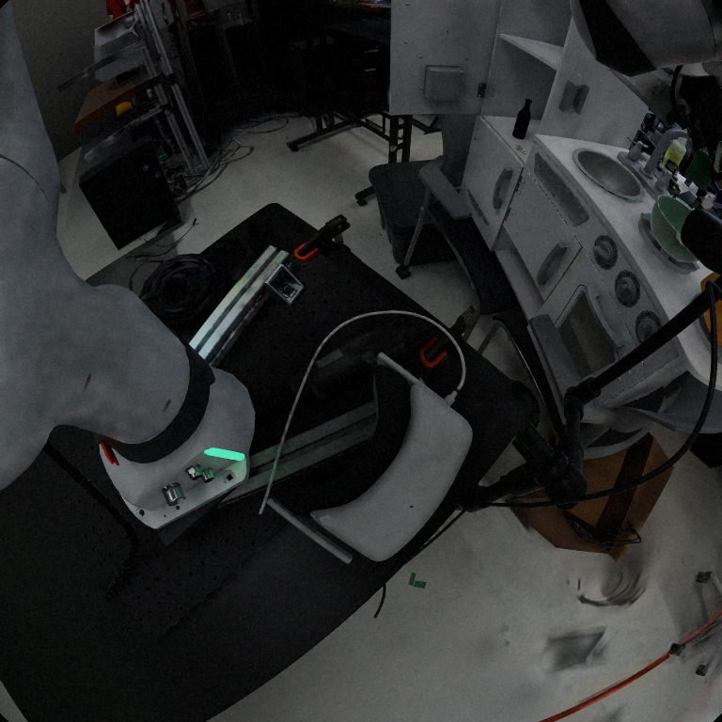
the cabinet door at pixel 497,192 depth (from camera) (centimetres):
71.8
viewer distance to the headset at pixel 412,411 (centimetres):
33.0
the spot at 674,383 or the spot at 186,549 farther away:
spot at 674,383
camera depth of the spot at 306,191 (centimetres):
169.8
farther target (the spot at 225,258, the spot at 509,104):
spot at 509,104
